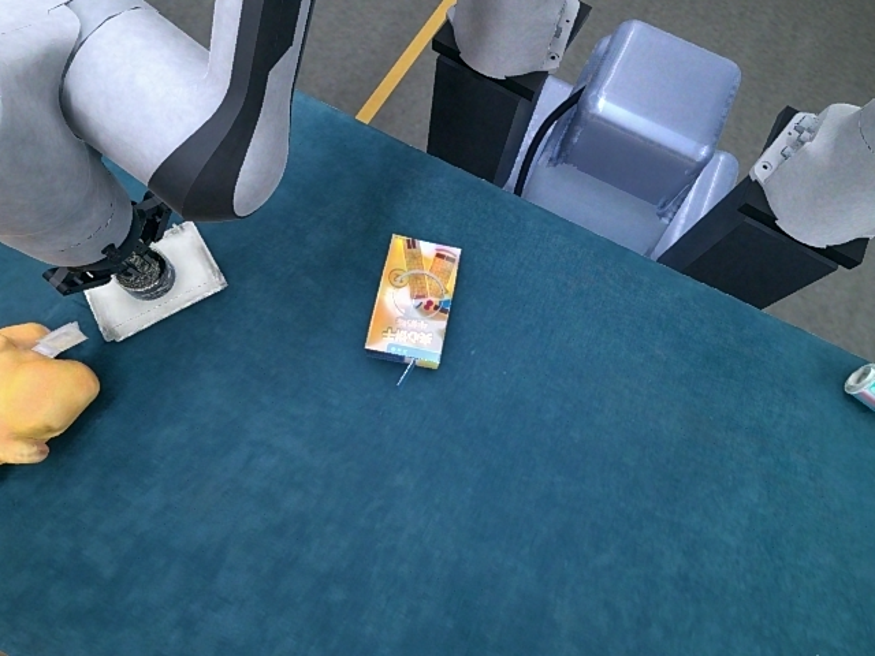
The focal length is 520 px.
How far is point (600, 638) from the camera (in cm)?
53.4
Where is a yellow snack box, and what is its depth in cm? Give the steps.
Pixel: (399, 343)
Opposite edges: (400, 361), (427, 242)
Apparent span = √((427 - 400)² + (361 - 242)²) = 122 px
Real span ≈ 15.1 cm
Distance from the camera = focal length × real span / apparent span = 520 × 15.1 / 122 = 64.4 cm
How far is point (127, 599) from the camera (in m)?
0.51
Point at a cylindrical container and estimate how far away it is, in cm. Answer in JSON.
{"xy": [168, 282], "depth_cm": 59.5}
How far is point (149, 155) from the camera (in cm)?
30.9
